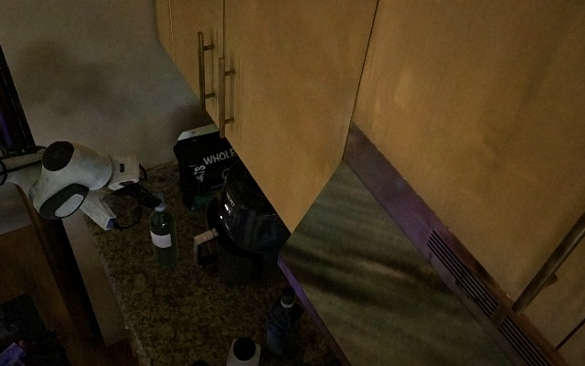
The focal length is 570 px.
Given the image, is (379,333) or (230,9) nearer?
(379,333)

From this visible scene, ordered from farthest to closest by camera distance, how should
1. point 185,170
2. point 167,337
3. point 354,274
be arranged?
1. point 185,170
2. point 167,337
3. point 354,274

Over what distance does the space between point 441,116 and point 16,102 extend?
1.234m

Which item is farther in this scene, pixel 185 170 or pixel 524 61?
pixel 185 170

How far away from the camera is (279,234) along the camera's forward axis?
1.581 metres

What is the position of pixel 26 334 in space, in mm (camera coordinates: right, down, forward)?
(-788, 447, 1692)

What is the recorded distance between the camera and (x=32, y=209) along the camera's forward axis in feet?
5.834

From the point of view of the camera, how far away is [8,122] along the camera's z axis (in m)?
1.511

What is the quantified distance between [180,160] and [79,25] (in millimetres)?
548

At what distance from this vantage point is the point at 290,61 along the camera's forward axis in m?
0.908

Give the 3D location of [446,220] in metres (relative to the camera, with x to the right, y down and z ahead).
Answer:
(0.184, 0.045, 0.685)

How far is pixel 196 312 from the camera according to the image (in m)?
1.663

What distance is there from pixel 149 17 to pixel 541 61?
119.2cm

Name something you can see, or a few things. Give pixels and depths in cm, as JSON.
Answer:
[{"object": "dark glass bottle", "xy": [280, 316], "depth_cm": 143.0}]

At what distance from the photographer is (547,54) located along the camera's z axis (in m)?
0.485

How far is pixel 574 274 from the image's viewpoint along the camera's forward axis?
539mm

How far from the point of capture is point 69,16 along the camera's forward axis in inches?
53.82

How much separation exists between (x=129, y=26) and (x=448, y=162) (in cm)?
108.3
